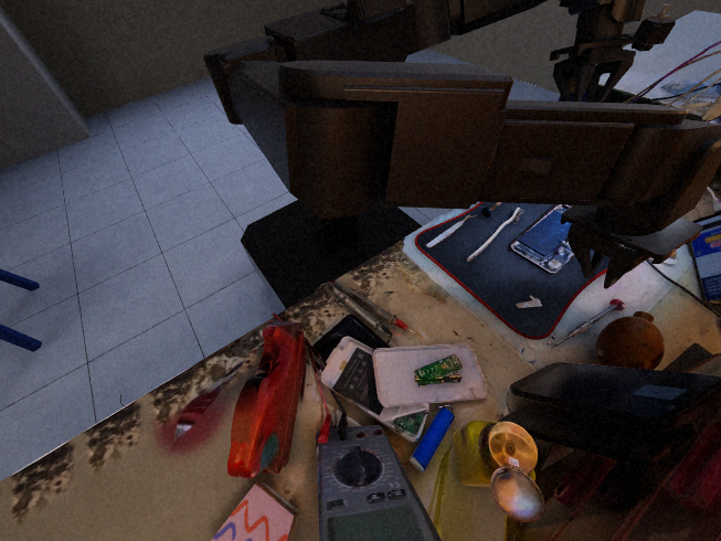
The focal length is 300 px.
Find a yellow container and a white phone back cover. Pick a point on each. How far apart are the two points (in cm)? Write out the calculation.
Yellow container: pixel (506, 460), depth ~ 25.0 cm
White phone back cover: pixel (401, 379), depth ~ 37.0 cm
Gap in the image plane ~ 6.3 cm
Depth gap = 37.0 - 25.0 = 12.0 cm
Total distance = sqrt(gap in the image plane**2 + depth gap**2) = sqrt(6.3**2 + 12.0**2) = 13.6 cm
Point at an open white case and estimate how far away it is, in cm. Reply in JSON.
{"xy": [357, 375], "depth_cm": 38.0}
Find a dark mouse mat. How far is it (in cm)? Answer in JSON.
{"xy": [490, 284], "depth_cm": 45.7}
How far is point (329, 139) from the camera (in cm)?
21.7
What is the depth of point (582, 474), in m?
0.276
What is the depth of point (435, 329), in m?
0.425
